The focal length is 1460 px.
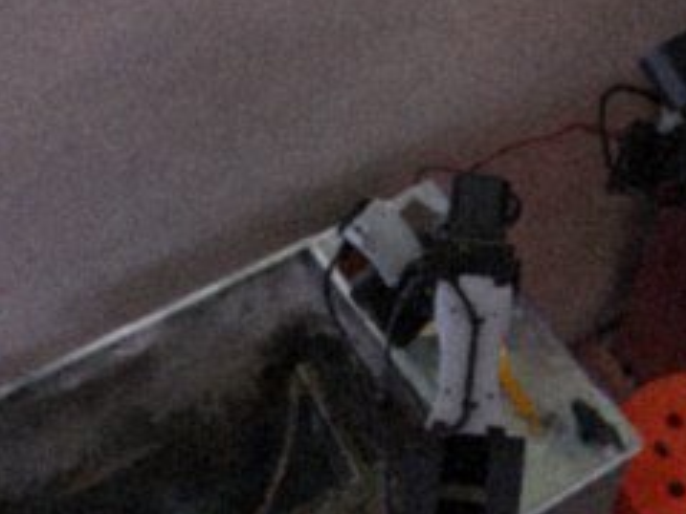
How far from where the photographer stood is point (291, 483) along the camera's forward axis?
6.113 ft

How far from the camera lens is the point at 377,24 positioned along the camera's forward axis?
1.562 meters

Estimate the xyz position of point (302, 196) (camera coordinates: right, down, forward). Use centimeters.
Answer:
(-4.6, -7.0, 171.3)

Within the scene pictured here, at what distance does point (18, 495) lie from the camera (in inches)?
64.96

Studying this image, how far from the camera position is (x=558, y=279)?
7.417ft

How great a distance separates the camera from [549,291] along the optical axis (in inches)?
89.61

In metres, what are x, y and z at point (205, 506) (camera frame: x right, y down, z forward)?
(-0.170, 0.309, 1.823)

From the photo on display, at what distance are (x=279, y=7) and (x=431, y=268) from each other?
358 millimetres

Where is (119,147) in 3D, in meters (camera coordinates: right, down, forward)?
(-0.222, -0.108, 1.479)

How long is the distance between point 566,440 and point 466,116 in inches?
17.71

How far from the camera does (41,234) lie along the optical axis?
150.9 cm

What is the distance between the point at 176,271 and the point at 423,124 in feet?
1.108

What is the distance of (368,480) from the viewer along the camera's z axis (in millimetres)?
1693

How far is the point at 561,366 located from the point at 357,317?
0.230 meters

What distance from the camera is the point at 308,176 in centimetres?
169.1

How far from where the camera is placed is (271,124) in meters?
1.587
